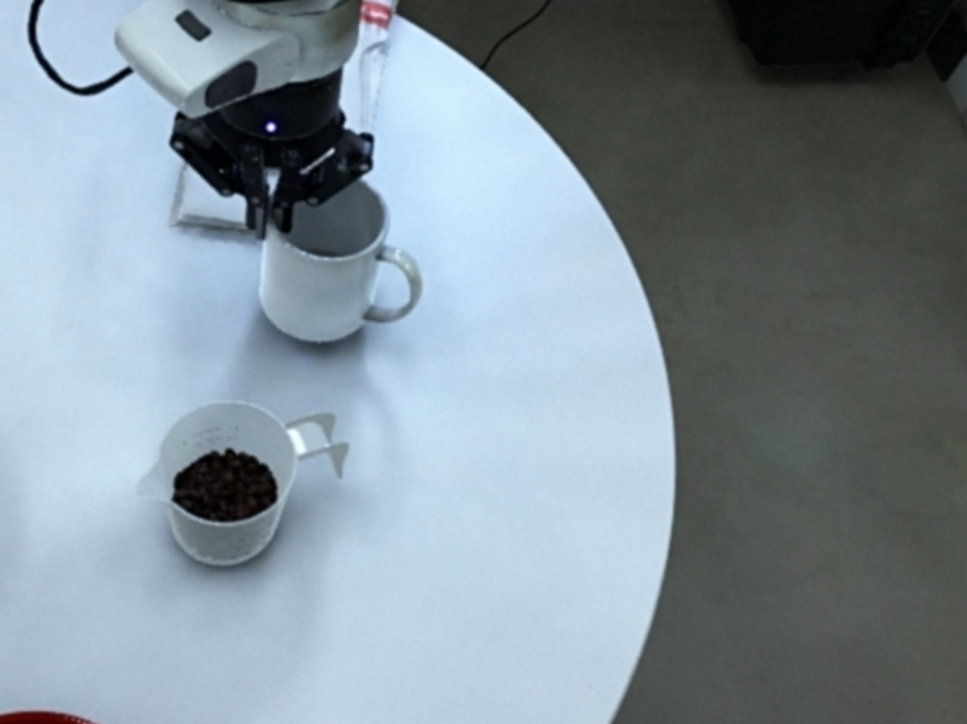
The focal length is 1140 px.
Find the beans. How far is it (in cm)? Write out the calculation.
Position in the image: (204, 481)
Edges: (177, 499), (226, 464)
Apparent size = √((226 − 177)² + (499 − 464)²) = 60 px
True size ≈ 3.7 cm
Distance = focal length × true size / apparent size = 1140 × 3.7 / 60 = 70.3 cm
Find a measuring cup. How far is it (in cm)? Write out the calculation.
Position in the image: (253, 423)
Edges: (193, 408), (282, 508)
Apparent size = √((282 − 193)² + (508 − 408)²) = 134 px
True size ≈ 8.3 cm
Distance = focal length × true size / apparent size = 1140 × 8.3 / 134 = 70.6 cm
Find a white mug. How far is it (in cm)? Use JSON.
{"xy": [345, 262], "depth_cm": 74.2}
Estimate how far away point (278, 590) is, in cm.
72.7
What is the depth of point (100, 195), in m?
0.877
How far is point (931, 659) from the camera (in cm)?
158.3
